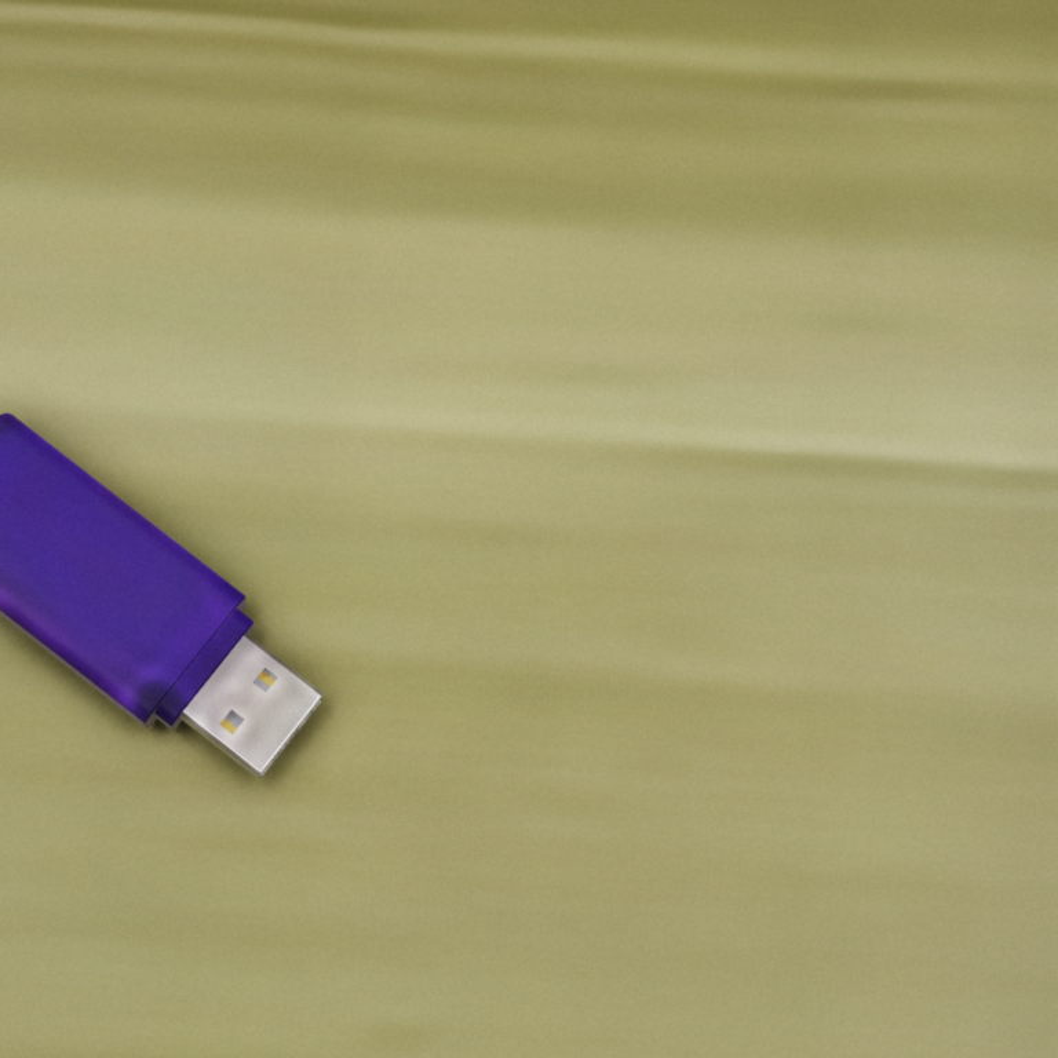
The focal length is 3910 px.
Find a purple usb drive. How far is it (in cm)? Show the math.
Location: (172, 615)
Endpoints: (67, 666), (168, 536)
Size in pixels = sqrt((168 - 67)**2 + (666 - 536)**2) = 165 px
Physical size ~ 1.9 cm
Distance = focal length * physical size / size in pixels = 3910 * 1.9 / 165 = 45.0 cm
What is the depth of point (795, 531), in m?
0.45
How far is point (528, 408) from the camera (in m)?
0.46
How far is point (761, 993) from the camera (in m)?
0.44
